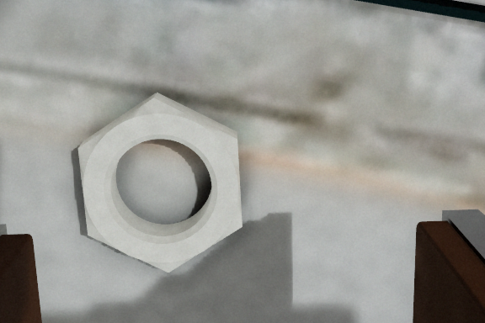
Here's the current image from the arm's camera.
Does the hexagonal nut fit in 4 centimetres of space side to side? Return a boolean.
True
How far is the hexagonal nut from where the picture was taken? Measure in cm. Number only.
12.0
